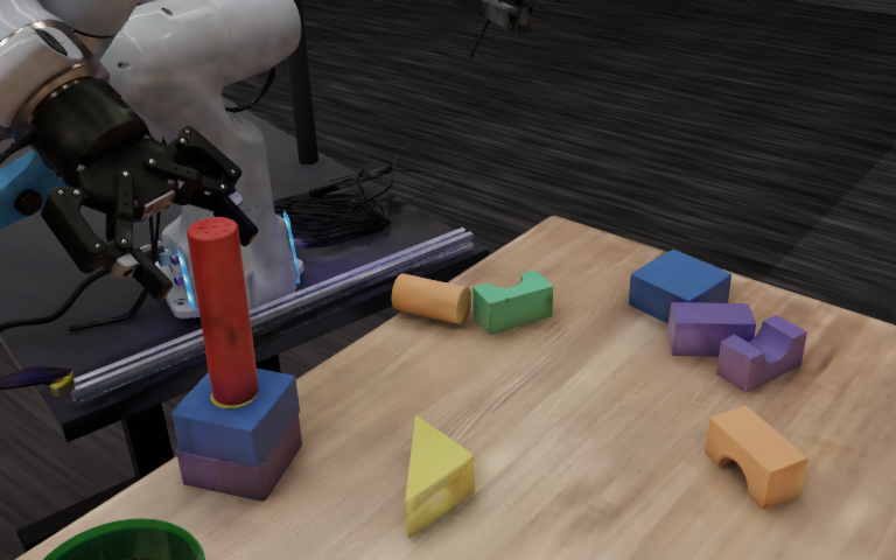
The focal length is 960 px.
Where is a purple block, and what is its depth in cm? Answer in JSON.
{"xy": [270, 476], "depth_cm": 78.7}
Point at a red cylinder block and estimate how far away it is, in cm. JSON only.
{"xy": [237, 351], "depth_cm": 74.9}
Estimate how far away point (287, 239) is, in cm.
124.8
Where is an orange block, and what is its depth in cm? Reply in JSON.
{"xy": [763, 473], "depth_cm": 74.6}
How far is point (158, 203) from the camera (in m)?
0.72
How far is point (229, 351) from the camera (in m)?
0.75
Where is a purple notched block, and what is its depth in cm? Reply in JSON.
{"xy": [757, 369], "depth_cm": 88.0}
